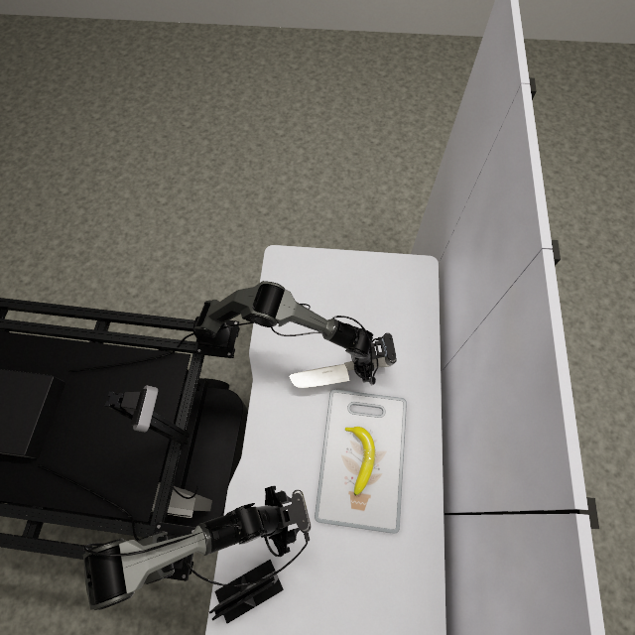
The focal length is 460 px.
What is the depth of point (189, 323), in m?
1.46
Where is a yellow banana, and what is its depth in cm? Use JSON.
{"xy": [366, 464], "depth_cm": 124.9}
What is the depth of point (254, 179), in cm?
264.6
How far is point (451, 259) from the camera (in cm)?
146.9
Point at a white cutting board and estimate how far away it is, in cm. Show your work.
Location: (335, 482)
Endpoints: (356, 527), (373, 394)
Size in the image = √((373 − 356)² + (527 − 394)²) = 134 px
True size ≈ 36.7 cm
Depth = focal length × true size / size in the image = 460 × 36.7 / 134 = 126.0 cm
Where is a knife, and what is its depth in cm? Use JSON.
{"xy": [322, 372], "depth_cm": 134.2}
